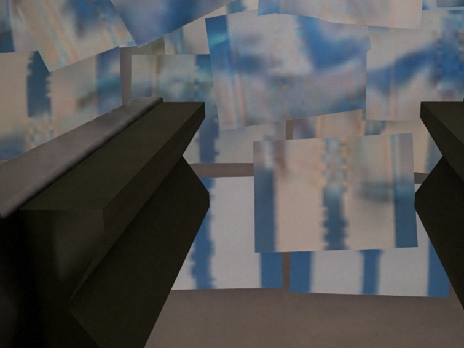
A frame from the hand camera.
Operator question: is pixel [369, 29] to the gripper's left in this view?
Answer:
No
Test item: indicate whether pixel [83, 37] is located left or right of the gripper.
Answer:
Left
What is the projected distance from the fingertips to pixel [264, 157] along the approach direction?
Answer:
Around 1.0cm
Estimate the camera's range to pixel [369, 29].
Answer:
Around 12.8cm
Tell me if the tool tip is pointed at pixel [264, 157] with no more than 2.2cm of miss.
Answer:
Yes
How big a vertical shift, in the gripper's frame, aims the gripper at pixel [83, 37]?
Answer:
Up by 1.9cm
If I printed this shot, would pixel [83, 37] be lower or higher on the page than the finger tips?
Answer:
Higher
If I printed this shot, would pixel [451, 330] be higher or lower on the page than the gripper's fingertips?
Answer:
Lower
